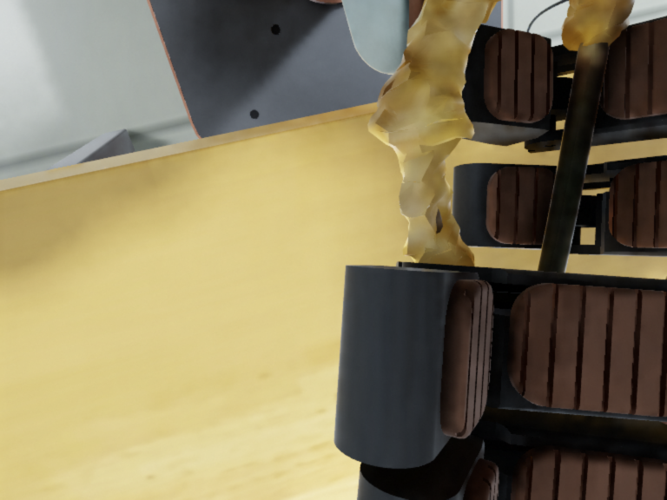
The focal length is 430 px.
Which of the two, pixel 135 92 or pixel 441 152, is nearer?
pixel 441 152

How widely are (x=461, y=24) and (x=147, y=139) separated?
0.858m

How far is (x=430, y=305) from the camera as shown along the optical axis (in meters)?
0.043

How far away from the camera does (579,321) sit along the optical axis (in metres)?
0.062

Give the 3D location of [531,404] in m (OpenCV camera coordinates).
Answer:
(0.029, 0.023, 0.063)

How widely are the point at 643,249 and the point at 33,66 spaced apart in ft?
3.000

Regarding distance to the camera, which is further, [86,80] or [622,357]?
[86,80]

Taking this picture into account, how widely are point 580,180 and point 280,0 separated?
0.554 m

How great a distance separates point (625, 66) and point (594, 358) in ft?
0.199

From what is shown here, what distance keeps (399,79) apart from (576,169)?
0.046 meters

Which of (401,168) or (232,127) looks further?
(232,127)

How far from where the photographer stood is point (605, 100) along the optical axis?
87 millimetres

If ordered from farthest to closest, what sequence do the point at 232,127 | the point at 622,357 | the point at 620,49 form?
the point at 232,127
the point at 620,49
the point at 622,357

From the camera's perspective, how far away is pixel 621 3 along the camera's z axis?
0.079m

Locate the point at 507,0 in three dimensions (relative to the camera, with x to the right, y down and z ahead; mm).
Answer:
(361, -518, 894)

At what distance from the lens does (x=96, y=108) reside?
30.63 inches

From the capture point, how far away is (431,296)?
0.043 m

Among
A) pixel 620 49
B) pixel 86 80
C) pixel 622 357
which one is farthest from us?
pixel 86 80

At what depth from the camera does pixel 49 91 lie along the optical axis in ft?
2.460

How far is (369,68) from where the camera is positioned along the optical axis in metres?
0.600

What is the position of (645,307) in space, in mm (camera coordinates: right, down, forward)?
(44, 8, 60)

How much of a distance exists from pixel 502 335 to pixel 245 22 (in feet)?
1.895

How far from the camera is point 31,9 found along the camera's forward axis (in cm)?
70.2
